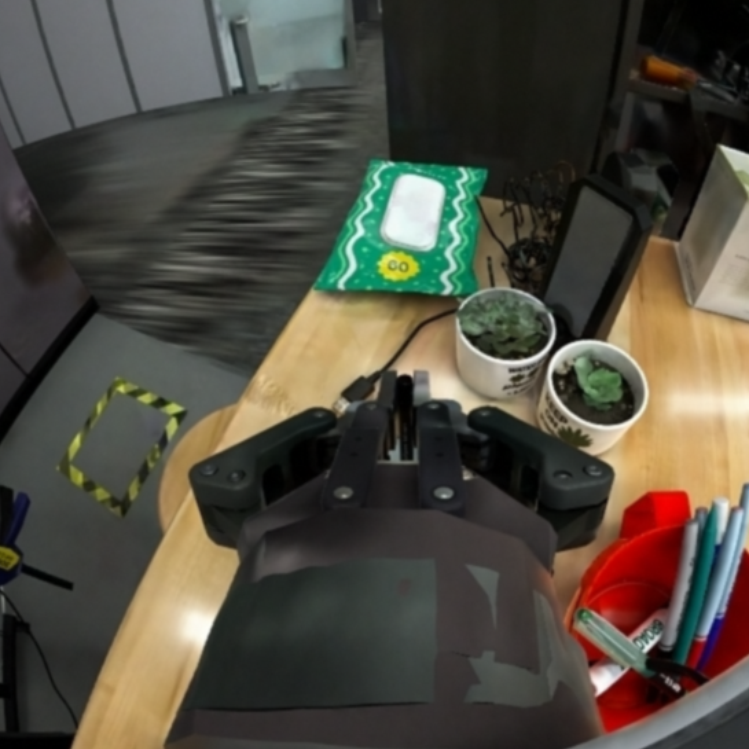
### Need to align with the white box near [733, 237]: what's my horizontal and vertical correction? Answer in m. Positive means right and down.
(0.315, -0.077)

### How far off is the white succulent pot near [617, 392] from the hand's fingertips? Answer in m.
0.185

### Estimate how much forward motion is left before the fingertips come level with the white box near [733, 237]. Answer in m.
0.176

